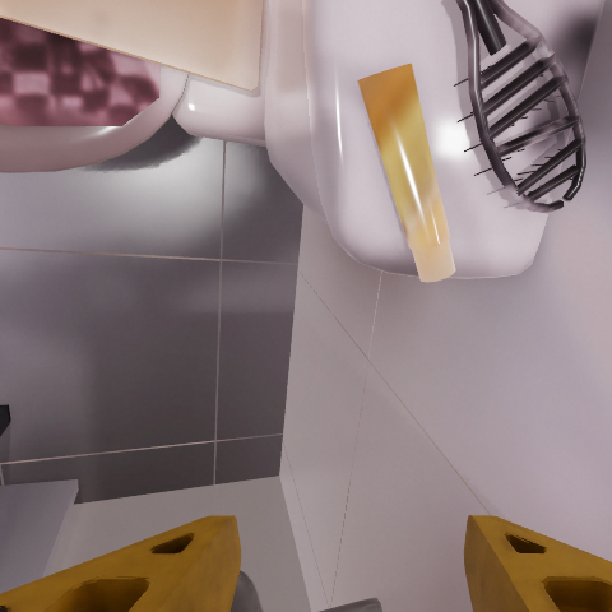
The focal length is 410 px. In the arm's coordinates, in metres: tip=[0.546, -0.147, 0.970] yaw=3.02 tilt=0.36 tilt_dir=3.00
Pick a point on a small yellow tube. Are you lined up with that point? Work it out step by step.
Small yellow tube: pixel (385, 94)
Spot straight below the gripper: (217, 187)
Error right in the image ≈ 0.065 m
Error up in the image ≈ 0.099 m
Image right, in the arm's axes = (cos(yaw), sin(yaw)) = (cos(3.02), sin(3.02)) = (-0.993, 0.121)
Image up, in the arm's axes = (-sin(yaw), cos(yaw)) = (-0.121, -0.993)
Move = error right × image right + error up × image up = 0.065 × (-0.993, 0.121) + 0.099 × (-0.121, -0.993) = (-0.077, -0.090) m
Goal = tip + move = (0.546, -0.147) + (-0.077, -0.090) = (0.469, -0.237) m
Length of the move = √((-0.077)² + (-0.090)²) = 0.118 m
Lined up (within 0.02 m)? 0.118 ≥ 0.02, so no
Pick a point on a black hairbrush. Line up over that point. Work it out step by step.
Black hairbrush: pixel (472, 18)
Spot straight below the gripper: (217, 187)
Error right in the image ≈ 0.104 m
Error up in the image ≈ 0.131 m
Image right, in the arm's axes = (cos(yaw), sin(yaw)) = (cos(3.02), sin(3.02)) = (-0.993, 0.121)
Image up, in the arm's axes = (-sin(yaw), cos(yaw)) = (-0.121, -0.993)
Move = error right × image right + error up × image up = 0.104 × (-0.993, 0.121) + 0.131 × (-0.121, -0.993) = (-0.119, -0.117) m
Goal = tip + move = (0.546, -0.147) + (-0.119, -0.117) = (0.427, -0.264) m
Length of the move = √((-0.119)² + (-0.117)²) = 0.167 m
Lined up to begin with (within 0.02 m)? 0.167 ≥ 0.02, so no
